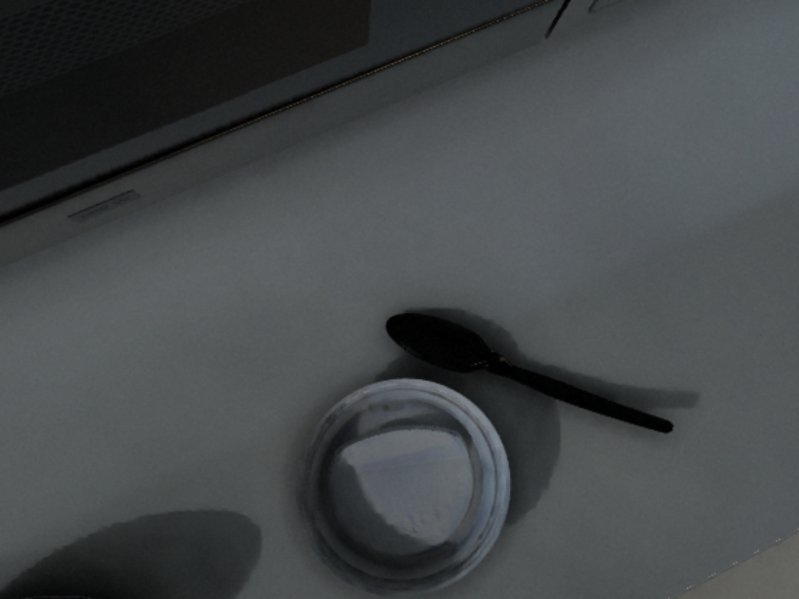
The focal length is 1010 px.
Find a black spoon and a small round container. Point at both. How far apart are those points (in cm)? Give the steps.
Black spoon: at (470, 356), depth ~ 45.5 cm
Small round container: at (418, 490), depth ~ 45.5 cm
Offset across the image ~ 6.5 cm
Depth offset = 45.5 - 45.5 = 0.0 cm
Straight-line distance = sqrt(offset across the image**2 + depth offset**2) = sqrt(6.5**2 + 0.0**2) = 6.5 cm
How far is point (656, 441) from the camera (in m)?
0.48
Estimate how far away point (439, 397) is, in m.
0.45
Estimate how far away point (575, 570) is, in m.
0.47
